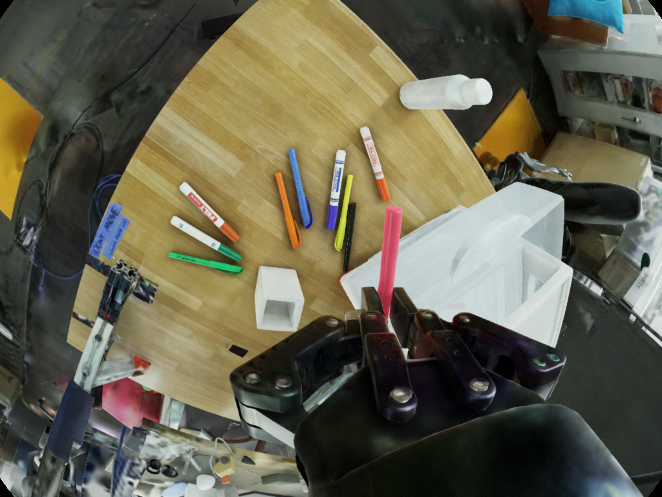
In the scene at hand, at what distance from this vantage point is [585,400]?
0.693m

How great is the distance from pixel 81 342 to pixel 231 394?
400 mm

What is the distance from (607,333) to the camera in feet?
2.468

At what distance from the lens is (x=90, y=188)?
0.911m

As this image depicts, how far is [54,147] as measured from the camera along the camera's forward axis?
2.510ft

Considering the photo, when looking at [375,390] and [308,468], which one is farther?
[375,390]

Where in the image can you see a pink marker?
(389, 239)

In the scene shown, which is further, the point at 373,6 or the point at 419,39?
the point at 419,39

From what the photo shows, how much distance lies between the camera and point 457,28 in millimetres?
1032

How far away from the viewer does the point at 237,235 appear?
17.21 inches

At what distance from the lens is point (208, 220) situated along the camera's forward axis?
16.69 inches

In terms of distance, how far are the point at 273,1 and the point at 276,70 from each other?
0.122 m

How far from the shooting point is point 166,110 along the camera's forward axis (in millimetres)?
333

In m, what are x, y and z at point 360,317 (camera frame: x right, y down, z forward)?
(0.013, 0.031, 0.123)

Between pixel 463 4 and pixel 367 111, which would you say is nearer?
pixel 367 111

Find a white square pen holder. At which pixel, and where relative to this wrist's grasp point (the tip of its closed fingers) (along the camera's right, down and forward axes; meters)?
(271, 312), offset (-0.134, 0.076, 0.292)

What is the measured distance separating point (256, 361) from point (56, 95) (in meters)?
1.536

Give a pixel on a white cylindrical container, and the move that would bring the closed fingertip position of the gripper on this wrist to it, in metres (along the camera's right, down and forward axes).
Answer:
(412, 92), offset (0.097, -0.280, 0.208)

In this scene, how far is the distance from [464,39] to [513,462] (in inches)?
66.72

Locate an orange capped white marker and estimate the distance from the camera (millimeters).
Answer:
(372,153), 436 millimeters

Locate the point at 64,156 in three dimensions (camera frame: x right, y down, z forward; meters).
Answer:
(-1.225, -0.420, 0.804)
